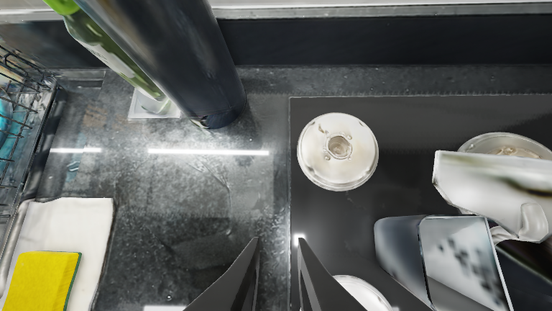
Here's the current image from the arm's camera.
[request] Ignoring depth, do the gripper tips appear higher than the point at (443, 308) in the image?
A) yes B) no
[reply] A)
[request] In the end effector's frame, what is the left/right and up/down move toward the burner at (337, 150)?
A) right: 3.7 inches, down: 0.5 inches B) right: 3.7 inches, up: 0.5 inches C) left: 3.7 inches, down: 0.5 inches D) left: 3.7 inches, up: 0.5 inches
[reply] A)
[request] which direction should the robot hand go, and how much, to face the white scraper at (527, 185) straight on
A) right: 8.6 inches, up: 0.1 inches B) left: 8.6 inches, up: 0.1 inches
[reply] A)
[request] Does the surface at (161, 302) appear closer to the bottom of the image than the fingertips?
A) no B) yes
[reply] B)
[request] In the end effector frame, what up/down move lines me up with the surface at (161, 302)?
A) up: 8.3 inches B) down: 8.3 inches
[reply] B)
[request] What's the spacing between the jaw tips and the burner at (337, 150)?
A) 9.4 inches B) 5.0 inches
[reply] A)
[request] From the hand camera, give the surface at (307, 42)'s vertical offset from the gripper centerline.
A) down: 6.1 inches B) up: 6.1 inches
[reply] B)
